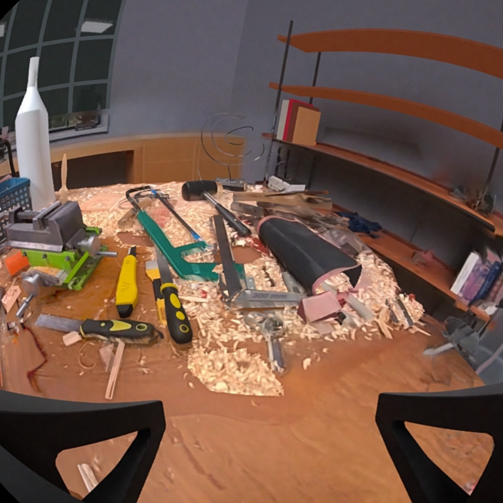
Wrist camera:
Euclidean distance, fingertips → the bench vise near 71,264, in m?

0.380 meters

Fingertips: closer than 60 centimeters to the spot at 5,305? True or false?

true

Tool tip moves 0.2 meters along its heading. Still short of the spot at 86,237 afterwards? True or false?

true

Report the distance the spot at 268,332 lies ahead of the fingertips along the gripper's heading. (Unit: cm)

24.1 centimeters

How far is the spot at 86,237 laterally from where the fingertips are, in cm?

left: 31.9 centimeters

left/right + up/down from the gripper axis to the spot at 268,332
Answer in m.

right: 0.004 meters, down: 0.016 meters

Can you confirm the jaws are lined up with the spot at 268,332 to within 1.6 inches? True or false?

true

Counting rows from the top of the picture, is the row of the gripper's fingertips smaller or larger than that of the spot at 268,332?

larger

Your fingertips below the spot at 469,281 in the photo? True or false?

true

